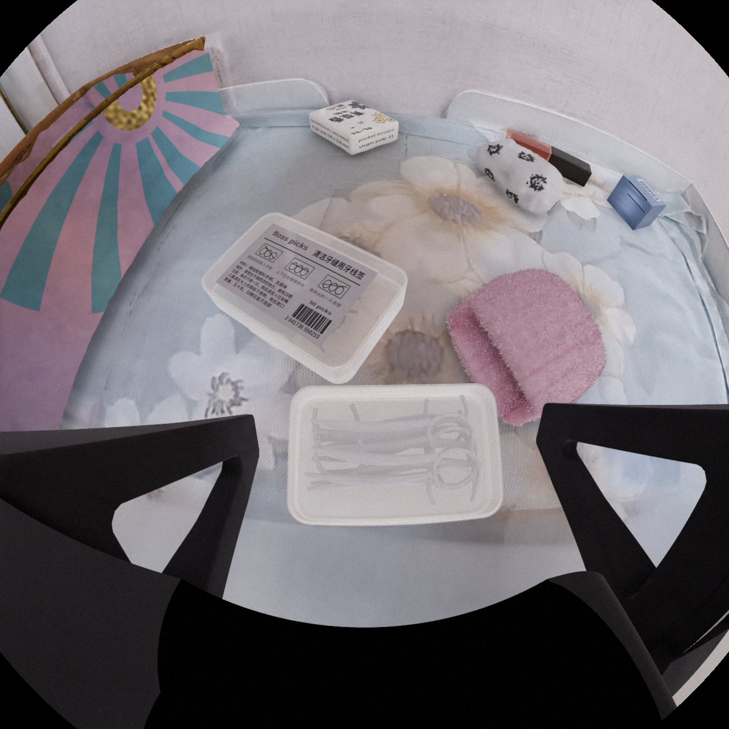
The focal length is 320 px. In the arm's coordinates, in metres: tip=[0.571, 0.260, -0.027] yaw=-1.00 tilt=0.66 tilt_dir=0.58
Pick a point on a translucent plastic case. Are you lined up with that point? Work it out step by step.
Translucent plastic case: at (413, 437)
Where the gripper would land if lowered vertically: (396, 442)
Error right in the image: about 0.007 m
Error up in the image: about 0.002 m
Image right, in the arm's axes = (cos(yaw), sin(yaw)) = (cos(-1.00), sin(-1.00)) = (0.540, -0.841)
Image up, in the arm's axes = (-sin(yaw), cos(yaw)) = (0.841, 0.540)
Move = error right * image right + error up * image up = 0.007 * (0.540, -0.841) + 0.002 * (0.841, 0.540) = (0.005, -0.005) m
New position = tip + move = (0.571, 0.260) + (0.005, -0.005) = (0.576, 0.255) m
Distance to move = sqrt(0.005^2 + (-0.005)^2) = 0.007 m
Lined up (within 0.02 m)? 0.007 < 0.02, so yes
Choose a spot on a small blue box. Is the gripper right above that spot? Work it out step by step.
Small blue box: at (639, 213)
Where the gripper would land if lowered vertically: (396, 442)
Error right in the image: about 0.212 m
Error up in the image: about 0.162 m
Image right, in the arm's axes = (cos(yaw), sin(yaw)) = (cos(-1.00), sin(-1.00)) = (0.540, -0.841)
Image up, in the arm's axes = (-sin(yaw), cos(yaw)) = (0.841, 0.540)
Move = error right * image right + error up * image up = 0.212 * (0.540, -0.841) + 0.162 * (0.841, 0.540) = (0.251, -0.091) m
New position = tip + move = (0.571, 0.260) + (0.251, -0.091) = (0.822, 0.169) m
Distance to move = sqrt(0.251^2 + (-0.091)^2) = 0.267 m
Lined up (within 0.02 m)? 0.267 >= 0.02, so no
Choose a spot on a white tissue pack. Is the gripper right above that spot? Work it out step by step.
White tissue pack: at (360, 122)
Where the gripper would land if lowered vertically: (396, 442)
Error right in the image: about -0.015 m
Error up in the image: about 0.226 m
Image right, in the arm's axes = (cos(yaw), sin(yaw)) = (cos(-1.00), sin(-1.00)) = (0.540, -0.841)
Image up, in the arm's axes = (-sin(yaw), cos(yaw)) = (0.841, 0.540)
Move = error right * image right + error up * image up = -0.015 * (0.540, -0.841) + 0.226 * (0.841, 0.540) = (0.182, 0.135) m
New position = tip + move = (0.571, 0.260) + (0.182, 0.135) = (0.753, 0.395) m
Distance to move = sqrt(0.182^2 + 0.135^2) = 0.227 m
Lined up (within 0.02 m)? 0.227 >= 0.02, so no
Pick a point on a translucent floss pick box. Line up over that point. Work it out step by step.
Translucent floss pick box: at (259, 283)
Where the gripper would land if lowered vertically: (396, 442)
Error right in the image: about -0.059 m
Error up in the image: about 0.069 m
Image right, in the arm's axes = (cos(yaw), sin(yaw)) = (cos(-1.00), sin(-1.00)) = (0.540, -0.841)
Image up, in the arm's axes = (-sin(yaw), cos(yaw)) = (0.841, 0.540)
Move = error right * image right + error up * image up = -0.059 * (0.540, -0.841) + 0.069 * (0.841, 0.540) = (0.026, 0.087) m
New position = tip + move = (0.571, 0.260) + (0.026, 0.087) = (0.597, 0.347) m
Distance to move = sqrt(0.026^2 + 0.087^2) = 0.091 m
Lined up before moving (within 0.02 m)? 0.091 >= 0.02, so no
